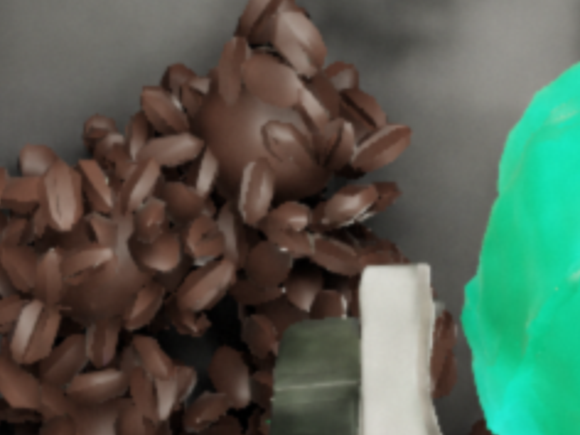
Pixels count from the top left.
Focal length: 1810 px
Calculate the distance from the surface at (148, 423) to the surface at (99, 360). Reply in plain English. Somewhere around 1 cm.
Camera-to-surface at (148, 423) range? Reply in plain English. Maybe 25 cm.
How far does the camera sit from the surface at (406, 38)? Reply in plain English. Estimated at 27 cm.
